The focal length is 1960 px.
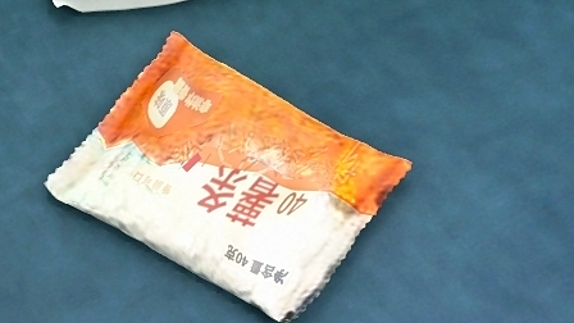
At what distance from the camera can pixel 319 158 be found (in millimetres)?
867

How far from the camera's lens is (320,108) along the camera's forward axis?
2.994 ft

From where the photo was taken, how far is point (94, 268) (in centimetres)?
86.2

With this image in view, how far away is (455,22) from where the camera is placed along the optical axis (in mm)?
942

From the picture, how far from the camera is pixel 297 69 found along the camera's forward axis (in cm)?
92.6

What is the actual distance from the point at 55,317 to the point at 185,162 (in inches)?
3.48

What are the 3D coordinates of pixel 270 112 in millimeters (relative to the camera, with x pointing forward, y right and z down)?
(882, -7, -22)

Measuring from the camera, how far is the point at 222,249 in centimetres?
84.2

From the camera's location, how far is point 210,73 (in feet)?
2.94

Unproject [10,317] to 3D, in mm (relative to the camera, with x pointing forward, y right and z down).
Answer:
(848, -120, 68)

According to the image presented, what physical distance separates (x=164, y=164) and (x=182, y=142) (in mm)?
14

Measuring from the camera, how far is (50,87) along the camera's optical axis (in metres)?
0.92

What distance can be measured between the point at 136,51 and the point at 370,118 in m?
0.12

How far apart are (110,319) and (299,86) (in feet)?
0.50

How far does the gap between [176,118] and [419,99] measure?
0.387ft

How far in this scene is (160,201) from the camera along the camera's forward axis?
2.806 feet

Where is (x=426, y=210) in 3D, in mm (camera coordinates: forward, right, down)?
(879, 62, 22)

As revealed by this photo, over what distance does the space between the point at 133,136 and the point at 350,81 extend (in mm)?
109
